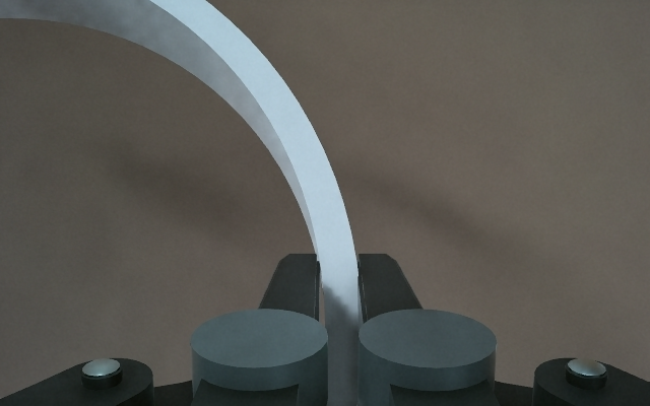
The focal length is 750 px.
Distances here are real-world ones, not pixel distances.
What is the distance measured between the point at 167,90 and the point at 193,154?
0.028m

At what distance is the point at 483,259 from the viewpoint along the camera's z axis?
0.911 ft

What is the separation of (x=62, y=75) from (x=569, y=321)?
213 mm

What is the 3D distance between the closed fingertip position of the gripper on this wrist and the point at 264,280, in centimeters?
13.4

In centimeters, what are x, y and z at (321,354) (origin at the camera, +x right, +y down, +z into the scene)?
(0.0, 1.9, 9.3)

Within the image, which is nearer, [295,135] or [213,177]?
[295,135]

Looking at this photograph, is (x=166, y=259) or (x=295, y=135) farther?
(x=166, y=259)

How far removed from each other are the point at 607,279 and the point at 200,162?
6.22 inches

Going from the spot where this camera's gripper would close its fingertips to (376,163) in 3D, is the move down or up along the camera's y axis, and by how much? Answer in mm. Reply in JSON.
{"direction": "up", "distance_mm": 35}

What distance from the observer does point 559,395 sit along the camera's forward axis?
3.45 inches

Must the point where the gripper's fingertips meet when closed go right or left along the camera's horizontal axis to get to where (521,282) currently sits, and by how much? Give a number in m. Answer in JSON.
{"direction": "right", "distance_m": 0.070}

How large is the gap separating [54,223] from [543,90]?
0.194 m

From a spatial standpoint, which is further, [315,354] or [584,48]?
[584,48]

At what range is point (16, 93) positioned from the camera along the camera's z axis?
28.8 centimetres

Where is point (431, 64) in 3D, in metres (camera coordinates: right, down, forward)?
(0.042, -0.055, 0.295)

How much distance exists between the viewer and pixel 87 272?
10.74 inches

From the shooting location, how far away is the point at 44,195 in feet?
0.915

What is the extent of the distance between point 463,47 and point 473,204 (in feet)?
0.210

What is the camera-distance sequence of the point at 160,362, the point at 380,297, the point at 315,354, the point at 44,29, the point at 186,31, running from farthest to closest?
the point at 44,29 → the point at 160,362 → the point at 186,31 → the point at 380,297 → the point at 315,354

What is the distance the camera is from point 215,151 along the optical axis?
28.4 centimetres

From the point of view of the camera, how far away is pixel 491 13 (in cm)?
30.0

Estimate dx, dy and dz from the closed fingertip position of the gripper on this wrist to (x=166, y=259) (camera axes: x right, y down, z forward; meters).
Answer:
(-0.061, 0.000, 0.132)

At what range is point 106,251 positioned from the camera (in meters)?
0.275

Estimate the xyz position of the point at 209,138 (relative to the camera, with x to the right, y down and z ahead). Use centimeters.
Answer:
(-4.4, -2.5, 28.6)

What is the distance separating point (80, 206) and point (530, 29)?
188 mm

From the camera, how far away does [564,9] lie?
11.88 inches

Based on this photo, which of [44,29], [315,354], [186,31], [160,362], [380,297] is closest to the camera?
[315,354]
